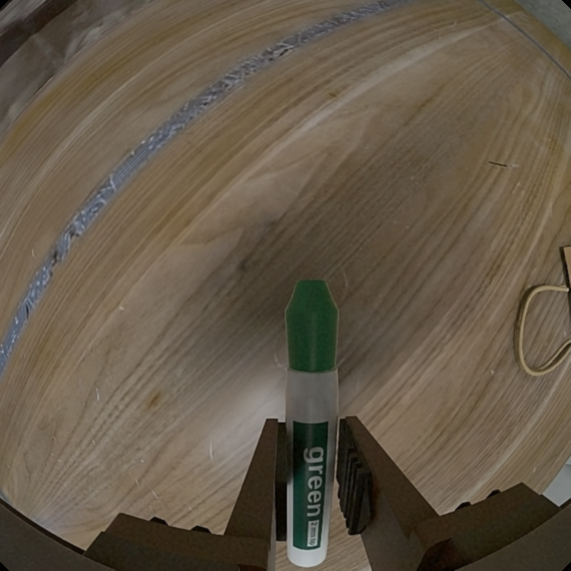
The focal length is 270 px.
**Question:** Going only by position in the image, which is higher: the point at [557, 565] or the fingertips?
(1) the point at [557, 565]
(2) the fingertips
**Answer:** 2

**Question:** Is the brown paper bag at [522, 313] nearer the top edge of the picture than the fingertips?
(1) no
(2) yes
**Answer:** 2

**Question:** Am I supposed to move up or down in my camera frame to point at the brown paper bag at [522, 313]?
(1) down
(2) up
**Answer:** 2

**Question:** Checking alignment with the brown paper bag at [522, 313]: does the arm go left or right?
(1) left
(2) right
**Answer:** 2

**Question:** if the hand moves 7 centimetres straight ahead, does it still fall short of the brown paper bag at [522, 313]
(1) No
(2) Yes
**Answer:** 1

